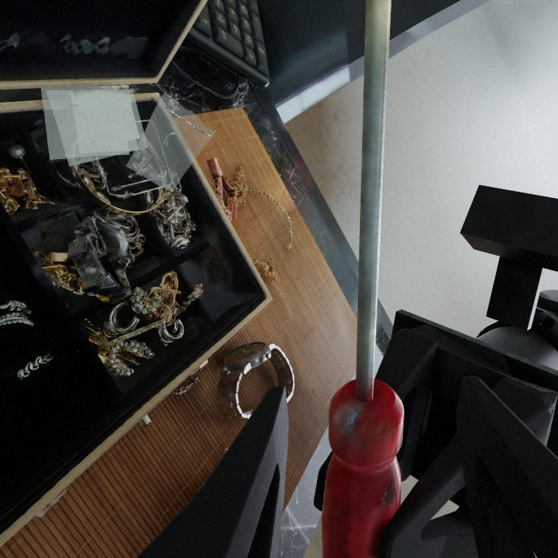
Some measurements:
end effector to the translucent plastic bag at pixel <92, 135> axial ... 0.197 meters
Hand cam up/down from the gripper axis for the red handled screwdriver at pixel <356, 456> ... Down
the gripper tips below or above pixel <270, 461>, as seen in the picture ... Above
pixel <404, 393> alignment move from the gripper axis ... Right by 0.017 meters / down by 0.062 meters
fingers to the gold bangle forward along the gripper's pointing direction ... 0.186 meters
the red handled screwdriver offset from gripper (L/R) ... Left by 0.003 meters
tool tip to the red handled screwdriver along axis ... 0.006 meters
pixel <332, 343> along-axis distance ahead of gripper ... 0.287 meters
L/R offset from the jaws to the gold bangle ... Left by 0.169 meters
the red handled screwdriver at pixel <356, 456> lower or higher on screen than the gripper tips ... Lower
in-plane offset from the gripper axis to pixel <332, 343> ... Left by 0.020 meters / down by 0.255 meters
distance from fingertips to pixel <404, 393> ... 0.085 meters
